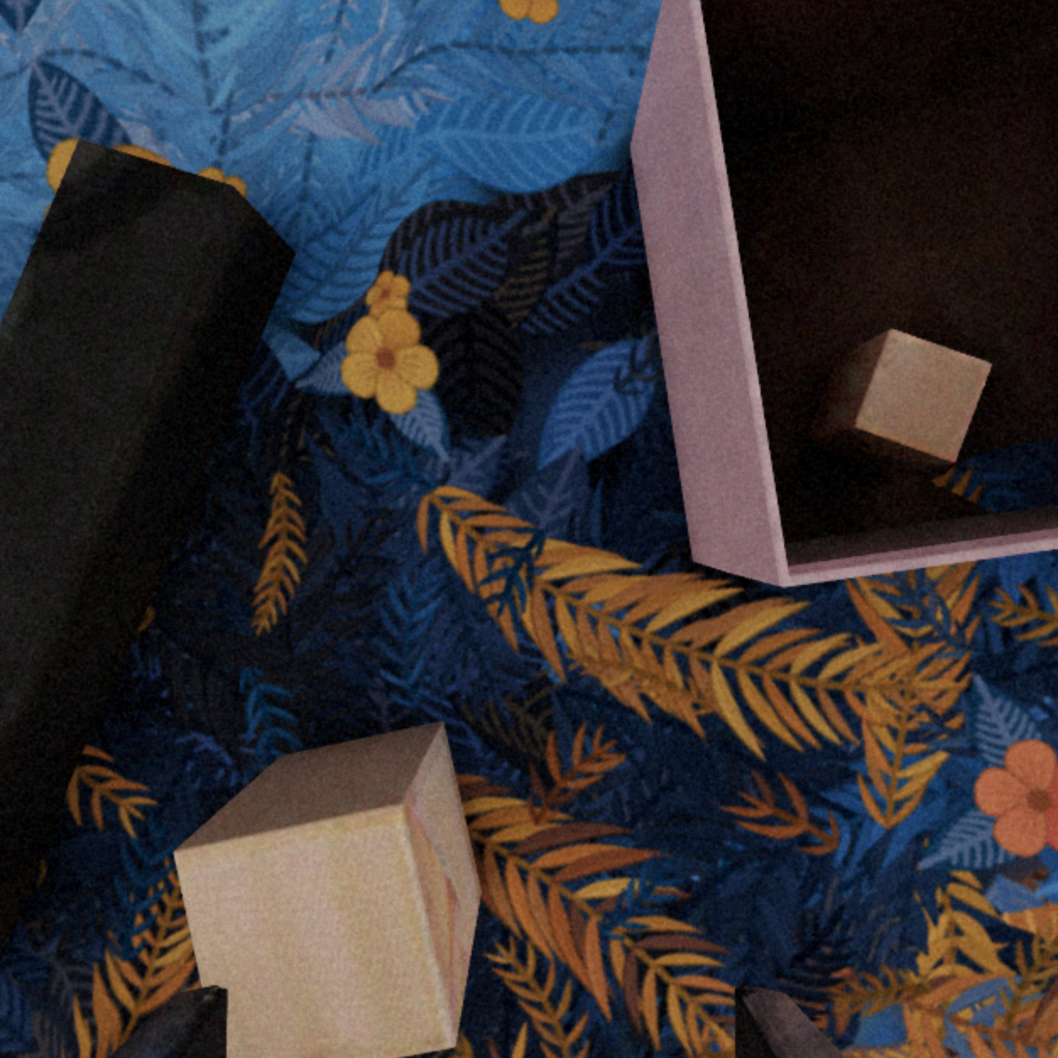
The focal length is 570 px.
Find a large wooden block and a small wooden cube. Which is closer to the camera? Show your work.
Large wooden block: at (347, 952), depth ~ 13.9 cm
Small wooden cube: at (869, 409), depth ~ 15.9 cm
Comparison: 13.9 < 15.9
Closer: large wooden block
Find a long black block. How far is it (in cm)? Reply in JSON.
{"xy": [134, 419], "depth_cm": 16.0}
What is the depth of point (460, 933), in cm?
16.1
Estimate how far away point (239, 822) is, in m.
0.149
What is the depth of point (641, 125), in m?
0.175
